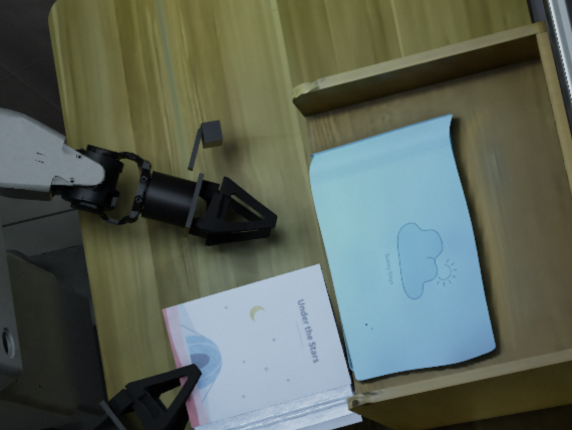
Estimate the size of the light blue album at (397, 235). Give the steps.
True size ≈ 24.0 cm
Edge pixels: (378, 134), (422, 367)
Size in pixels = √((422 - 378)² + (367 - 134)²) = 237 px
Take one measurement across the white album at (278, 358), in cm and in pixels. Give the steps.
True size ≈ 16.5 cm
Edge pixels: (197, 381), (341, 342)
Size in pixels = √((341 - 197)² + (381 - 342)²) = 149 px
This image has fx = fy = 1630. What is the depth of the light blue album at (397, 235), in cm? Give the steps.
Distance = focal length · true size / size in pixels = 1630 · 24.0 / 237 = 165.1 cm
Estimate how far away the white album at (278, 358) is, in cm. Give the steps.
Distance = focal length · true size / size in pixels = 1630 · 16.5 / 149 = 180.5 cm
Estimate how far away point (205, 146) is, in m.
1.950
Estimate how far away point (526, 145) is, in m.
1.644
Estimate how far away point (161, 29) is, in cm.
210.8
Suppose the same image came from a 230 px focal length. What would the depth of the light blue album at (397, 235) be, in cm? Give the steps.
Distance = focal length · true size / size in pixels = 230 · 24.0 / 237 = 23.3 cm
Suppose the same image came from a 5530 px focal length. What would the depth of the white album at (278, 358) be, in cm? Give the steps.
Distance = focal length · true size / size in pixels = 5530 · 16.5 / 149 = 612.4 cm
